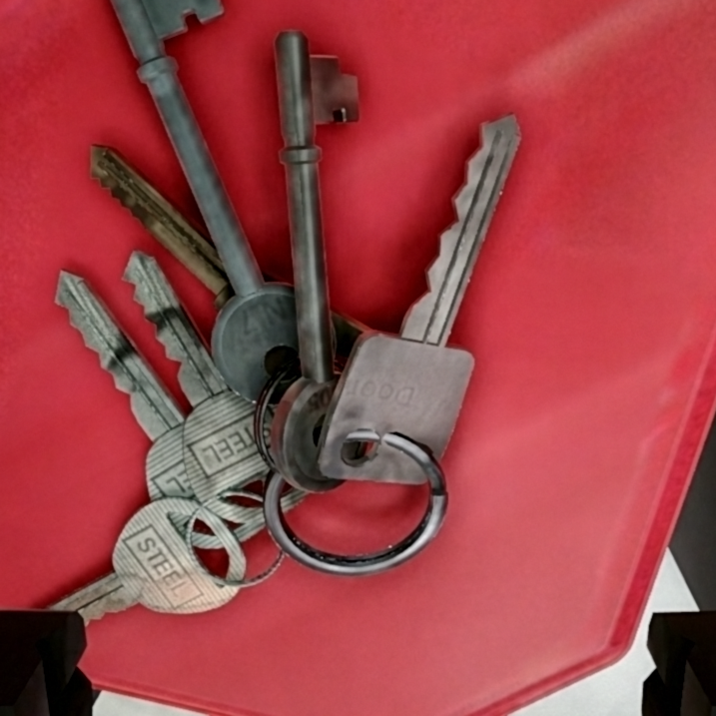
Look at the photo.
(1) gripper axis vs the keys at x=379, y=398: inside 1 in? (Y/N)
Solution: Y.
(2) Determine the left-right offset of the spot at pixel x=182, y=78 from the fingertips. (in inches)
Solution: 1.2 in left.
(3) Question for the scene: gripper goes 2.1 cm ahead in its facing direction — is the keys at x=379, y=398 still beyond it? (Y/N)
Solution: Y.
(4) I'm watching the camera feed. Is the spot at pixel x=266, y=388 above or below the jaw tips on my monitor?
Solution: The spot at pixel x=266, y=388 appears above the jaw tips in the 2D image.
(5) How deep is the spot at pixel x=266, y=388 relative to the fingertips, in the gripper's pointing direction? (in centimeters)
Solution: Around 4.3 cm forward.
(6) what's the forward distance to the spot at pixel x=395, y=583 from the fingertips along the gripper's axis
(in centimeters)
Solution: 5.6 cm ahead.
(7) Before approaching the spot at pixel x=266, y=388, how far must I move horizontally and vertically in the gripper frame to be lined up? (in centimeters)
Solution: Go 1.6 cm left and 1.6 cm up.
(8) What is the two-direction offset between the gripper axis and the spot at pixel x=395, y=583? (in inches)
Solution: You'd move 0.2 in right and 1.0 in down.
